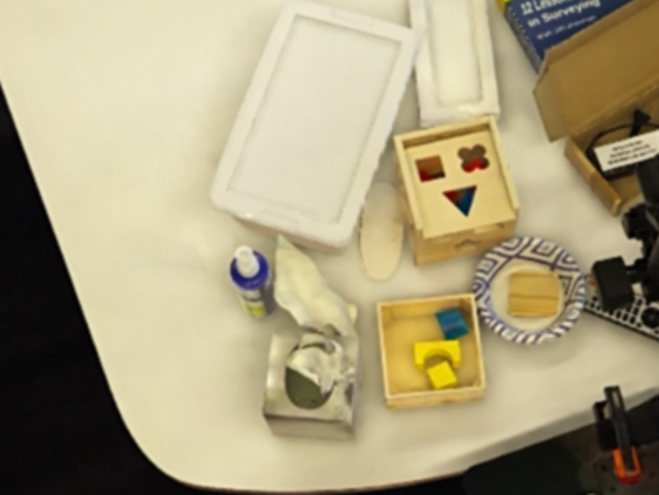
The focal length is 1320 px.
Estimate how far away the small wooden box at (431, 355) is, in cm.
176.8
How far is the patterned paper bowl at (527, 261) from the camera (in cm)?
178.0
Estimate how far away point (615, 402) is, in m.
1.579
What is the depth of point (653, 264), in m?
1.602
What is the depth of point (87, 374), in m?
2.597
